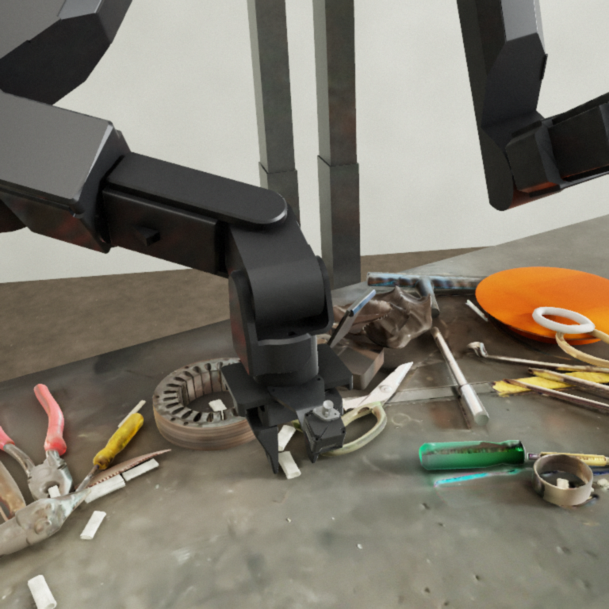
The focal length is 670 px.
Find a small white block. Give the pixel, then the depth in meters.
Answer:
[293, 469], 0.609 meters

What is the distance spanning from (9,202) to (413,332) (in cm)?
45.1

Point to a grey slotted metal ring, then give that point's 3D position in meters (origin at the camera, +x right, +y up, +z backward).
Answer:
[238,430], at (-0.064, -0.122, -0.645)

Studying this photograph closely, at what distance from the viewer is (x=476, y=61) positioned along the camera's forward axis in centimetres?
85.4

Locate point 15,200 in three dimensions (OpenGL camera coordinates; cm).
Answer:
(-23.6, 8.5, -54.3)

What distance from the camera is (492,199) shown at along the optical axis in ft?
3.062

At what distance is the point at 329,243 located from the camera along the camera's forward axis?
1053mm

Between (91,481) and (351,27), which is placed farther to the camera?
(351,27)

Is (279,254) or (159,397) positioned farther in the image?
(159,397)

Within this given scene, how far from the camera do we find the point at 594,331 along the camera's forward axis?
0.750m

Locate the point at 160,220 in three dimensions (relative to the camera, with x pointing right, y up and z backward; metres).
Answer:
(-0.119, 0.069, -0.551)

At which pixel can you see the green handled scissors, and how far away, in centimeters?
[383,390], 71.5 centimeters

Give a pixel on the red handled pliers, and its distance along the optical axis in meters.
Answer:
(53, 445), 0.645 meters

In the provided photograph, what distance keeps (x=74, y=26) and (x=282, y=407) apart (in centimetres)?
40.4

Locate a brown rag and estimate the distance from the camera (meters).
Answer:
(380, 317), 0.824 meters

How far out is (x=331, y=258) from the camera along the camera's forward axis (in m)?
1.058

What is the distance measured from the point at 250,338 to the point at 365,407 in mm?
208

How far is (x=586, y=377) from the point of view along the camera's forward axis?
72.2 cm

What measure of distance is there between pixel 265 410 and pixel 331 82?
1.835ft

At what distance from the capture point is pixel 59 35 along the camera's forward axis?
0.617 m

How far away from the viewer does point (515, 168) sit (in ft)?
2.783

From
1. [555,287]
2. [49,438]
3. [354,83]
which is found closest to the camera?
[49,438]
